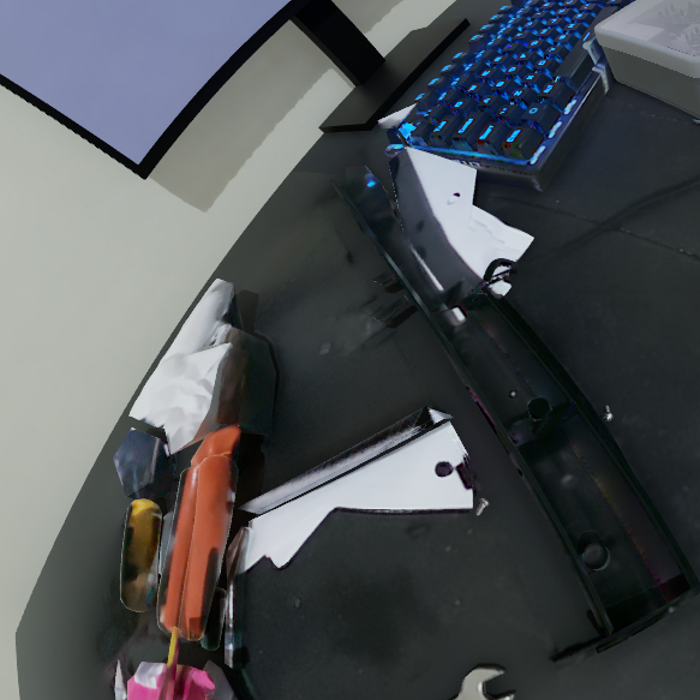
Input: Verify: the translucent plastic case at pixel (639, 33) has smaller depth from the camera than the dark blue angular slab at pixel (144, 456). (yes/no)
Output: yes
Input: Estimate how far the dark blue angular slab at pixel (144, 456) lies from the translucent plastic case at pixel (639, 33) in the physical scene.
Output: 47.3 cm
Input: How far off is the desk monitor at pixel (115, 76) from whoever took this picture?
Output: 29.4 cm
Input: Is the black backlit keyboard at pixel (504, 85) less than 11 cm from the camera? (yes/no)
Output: no
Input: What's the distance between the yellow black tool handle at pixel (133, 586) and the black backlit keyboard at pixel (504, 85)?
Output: 42.8 cm
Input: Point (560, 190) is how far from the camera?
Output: 21.0 cm
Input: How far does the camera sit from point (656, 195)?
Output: 16.8 cm
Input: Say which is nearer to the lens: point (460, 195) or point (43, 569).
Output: point (460, 195)
